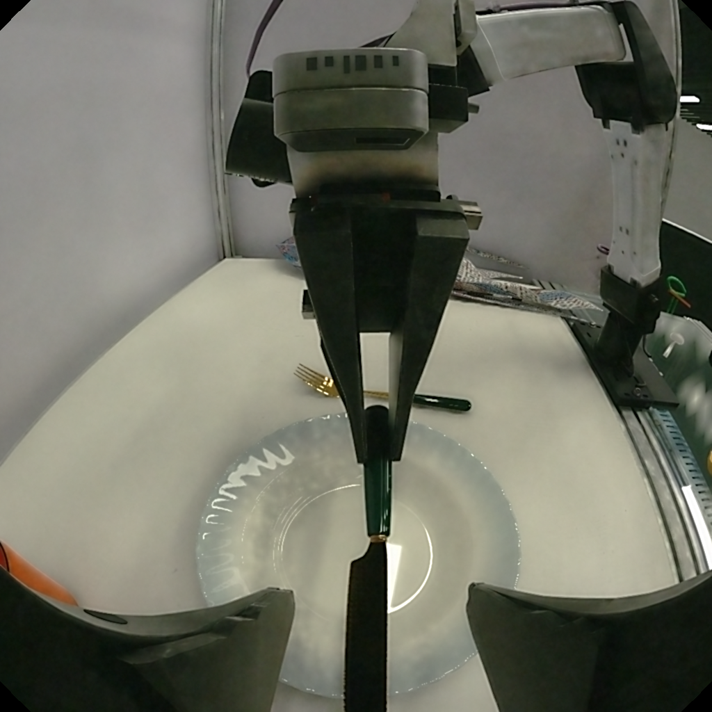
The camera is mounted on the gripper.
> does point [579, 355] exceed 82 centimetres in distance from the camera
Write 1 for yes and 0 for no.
0
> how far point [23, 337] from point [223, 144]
Approximately 57.8 centimetres
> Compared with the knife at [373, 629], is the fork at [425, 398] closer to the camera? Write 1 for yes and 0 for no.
0
